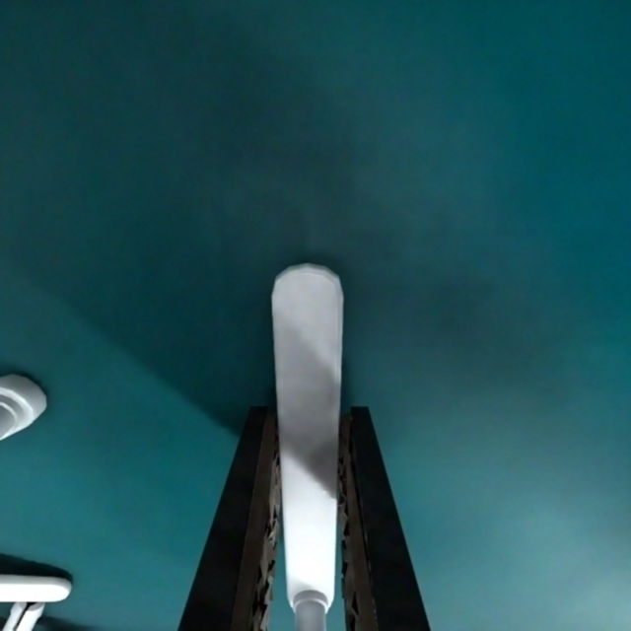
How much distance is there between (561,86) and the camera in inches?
2.79

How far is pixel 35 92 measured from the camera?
7.1 centimetres

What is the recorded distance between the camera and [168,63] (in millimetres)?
69

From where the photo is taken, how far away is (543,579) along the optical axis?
13.5cm

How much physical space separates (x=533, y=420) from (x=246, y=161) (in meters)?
0.096

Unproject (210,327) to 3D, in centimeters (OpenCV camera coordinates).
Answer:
(-2.5, 0.3, 9.3)

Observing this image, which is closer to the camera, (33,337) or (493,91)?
(493,91)

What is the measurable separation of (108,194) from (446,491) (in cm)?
11.7

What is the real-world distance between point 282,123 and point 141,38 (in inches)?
1.07

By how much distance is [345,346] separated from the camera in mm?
95

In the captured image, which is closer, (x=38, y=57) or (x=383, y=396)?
(x=38, y=57)

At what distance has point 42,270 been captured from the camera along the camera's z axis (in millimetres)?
86

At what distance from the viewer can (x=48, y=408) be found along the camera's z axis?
4.06 inches

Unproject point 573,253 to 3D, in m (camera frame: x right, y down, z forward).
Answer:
(0.055, -0.013, 0.085)

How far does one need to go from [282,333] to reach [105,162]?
0.048 metres

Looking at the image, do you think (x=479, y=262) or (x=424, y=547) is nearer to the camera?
(x=479, y=262)

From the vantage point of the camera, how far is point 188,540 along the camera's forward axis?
0.415 ft
